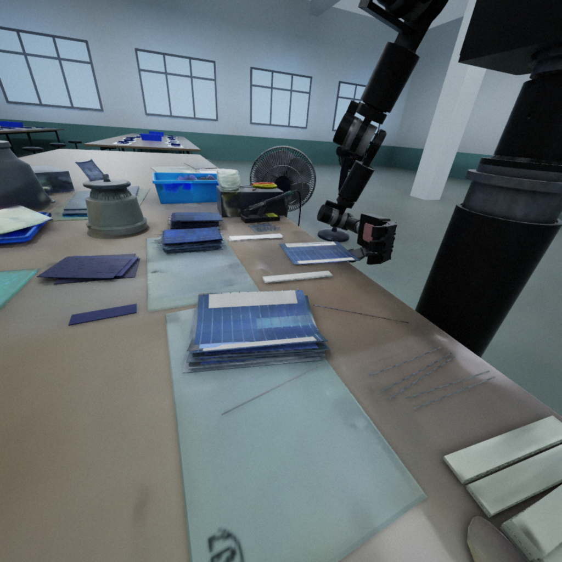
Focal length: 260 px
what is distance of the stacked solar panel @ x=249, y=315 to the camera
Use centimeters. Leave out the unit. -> 49
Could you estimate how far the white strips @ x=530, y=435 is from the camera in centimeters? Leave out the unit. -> 32
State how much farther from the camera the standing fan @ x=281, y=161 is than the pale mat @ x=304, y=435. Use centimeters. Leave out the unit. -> 106
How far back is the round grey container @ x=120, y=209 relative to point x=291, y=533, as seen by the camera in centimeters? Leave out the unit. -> 55
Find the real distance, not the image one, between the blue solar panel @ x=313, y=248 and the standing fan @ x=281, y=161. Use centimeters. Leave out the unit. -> 77
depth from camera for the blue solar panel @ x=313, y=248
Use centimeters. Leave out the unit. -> 83
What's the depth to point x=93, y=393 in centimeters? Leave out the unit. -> 34
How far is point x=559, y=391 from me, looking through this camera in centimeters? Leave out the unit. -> 135
